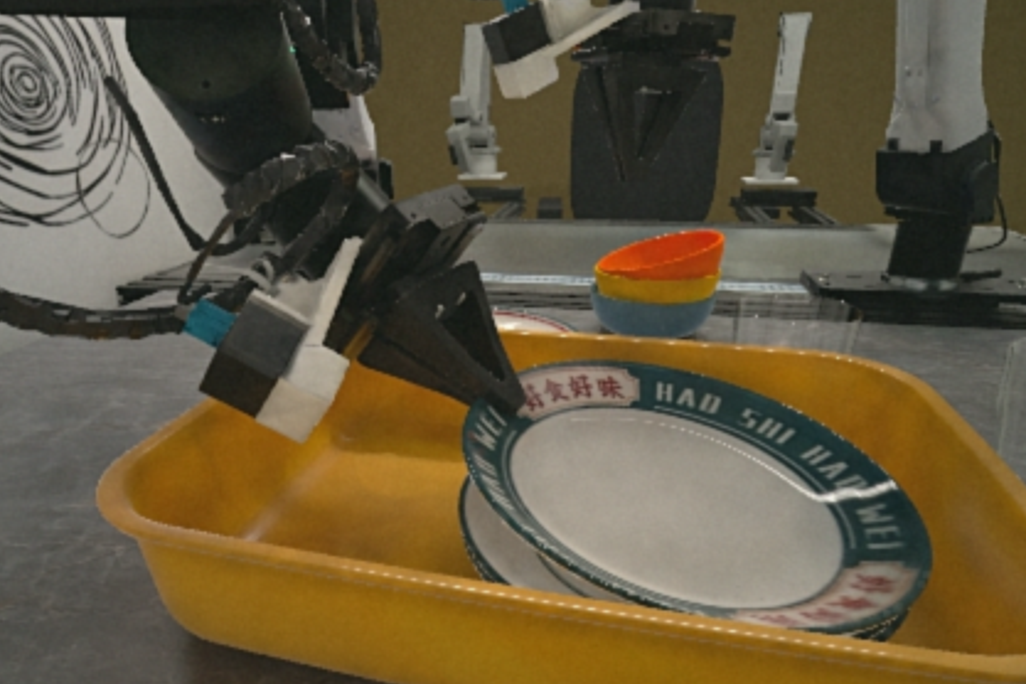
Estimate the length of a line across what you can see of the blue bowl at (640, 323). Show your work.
Physical span ≈ 10.2 cm
Opposite edges: (593, 307), (708, 316)
Span in the image = √((708 - 593)² + (316 - 307)²) = 115 px
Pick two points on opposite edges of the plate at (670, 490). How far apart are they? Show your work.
Physical span ≈ 19.4 cm
Opposite edges: (462, 457), (927, 528)
Span in the image = √((927 - 462)² + (528 - 457)²) = 470 px
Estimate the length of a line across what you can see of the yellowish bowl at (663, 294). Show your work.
Physical span ≈ 10.1 cm
Opposite edges: (598, 283), (715, 286)
Span in the image = √((715 - 598)² + (286 - 283)²) = 117 px
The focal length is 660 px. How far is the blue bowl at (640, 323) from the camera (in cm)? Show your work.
Distance from the camera = focal length · physical span / span in the image = 660 · 10.2 / 115 = 58.5 cm
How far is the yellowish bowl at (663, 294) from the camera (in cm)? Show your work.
Distance from the camera = focal length · physical span / span in the image = 660 · 10.1 / 117 = 57.0 cm
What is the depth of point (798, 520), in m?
0.30
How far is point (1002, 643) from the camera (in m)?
0.23
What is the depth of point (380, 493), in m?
0.38
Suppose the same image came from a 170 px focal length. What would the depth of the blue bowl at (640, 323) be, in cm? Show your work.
Distance from the camera = focal length · physical span / span in the image = 170 · 10.2 / 115 = 15.1 cm
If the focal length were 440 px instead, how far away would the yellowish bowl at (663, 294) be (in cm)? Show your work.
Distance from the camera = focal length · physical span / span in the image = 440 · 10.1 / 117 = 38.0 cm
